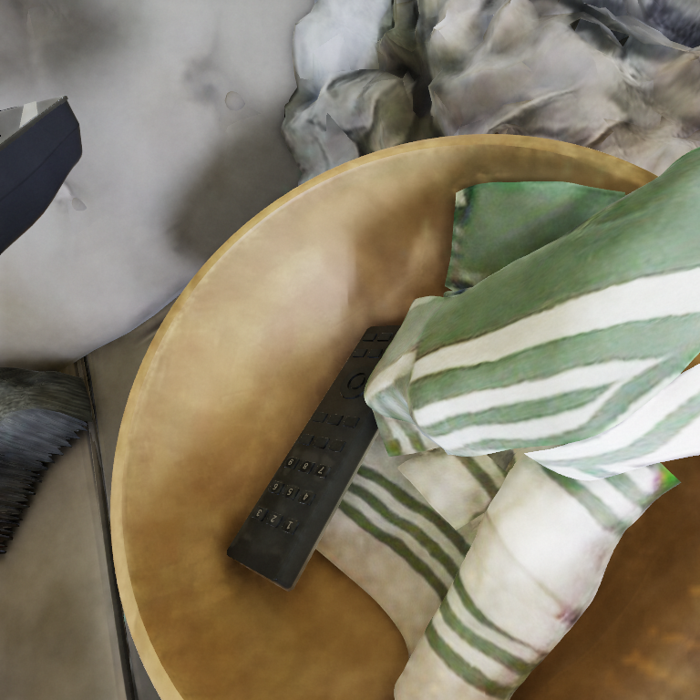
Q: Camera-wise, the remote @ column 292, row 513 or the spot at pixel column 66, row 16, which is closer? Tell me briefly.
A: Going with the remote @ column 292, row 513.
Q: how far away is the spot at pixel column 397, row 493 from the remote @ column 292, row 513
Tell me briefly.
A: Around 7.2 cm.
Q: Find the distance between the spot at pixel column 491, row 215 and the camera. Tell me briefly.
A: 25.5 cm, roughly.
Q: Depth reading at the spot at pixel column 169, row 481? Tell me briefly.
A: I'd say 25.5 cm.
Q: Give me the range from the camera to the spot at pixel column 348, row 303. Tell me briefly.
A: The depth is 32.0 cm.
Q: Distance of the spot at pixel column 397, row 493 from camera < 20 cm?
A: Nope.
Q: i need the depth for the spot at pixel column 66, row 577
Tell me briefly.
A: Somewhere near 38.3 cm.
